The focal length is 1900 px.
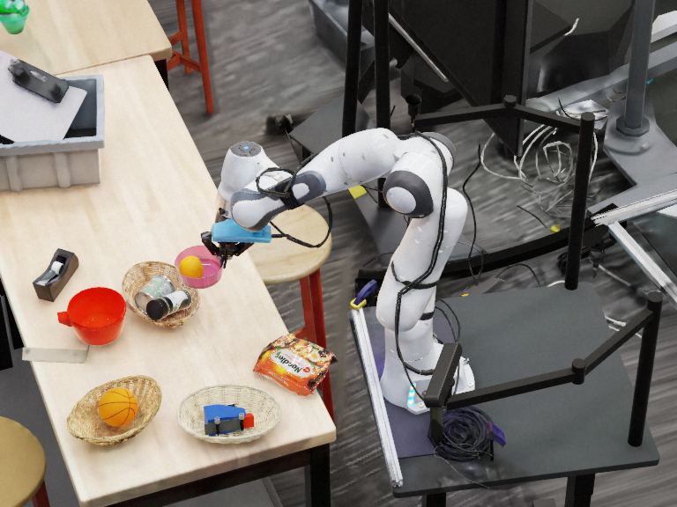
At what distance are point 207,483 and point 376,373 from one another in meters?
0.513

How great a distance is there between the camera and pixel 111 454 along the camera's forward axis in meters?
4.243

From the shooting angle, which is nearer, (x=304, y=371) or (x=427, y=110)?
(x=304, y=371)

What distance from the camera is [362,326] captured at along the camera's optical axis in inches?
183.08

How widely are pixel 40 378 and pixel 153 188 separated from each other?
2.327 feet

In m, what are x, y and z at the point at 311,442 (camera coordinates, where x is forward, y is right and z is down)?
(4.289, -0.061, 0.427)

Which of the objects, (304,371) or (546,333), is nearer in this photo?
(304,371)

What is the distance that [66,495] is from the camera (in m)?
5.467

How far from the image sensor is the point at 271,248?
204.72 inches

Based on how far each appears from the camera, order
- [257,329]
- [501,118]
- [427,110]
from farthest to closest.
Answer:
[427,110], [501,118], [257,329]

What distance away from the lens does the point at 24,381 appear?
5.809 metres

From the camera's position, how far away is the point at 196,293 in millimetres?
4549

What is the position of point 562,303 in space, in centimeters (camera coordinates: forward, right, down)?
(473.7, 55.9, 12.4)

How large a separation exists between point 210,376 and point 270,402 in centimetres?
19.3

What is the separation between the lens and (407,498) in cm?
544.2

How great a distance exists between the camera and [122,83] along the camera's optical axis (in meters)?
5.245

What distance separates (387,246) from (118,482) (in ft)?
6.264
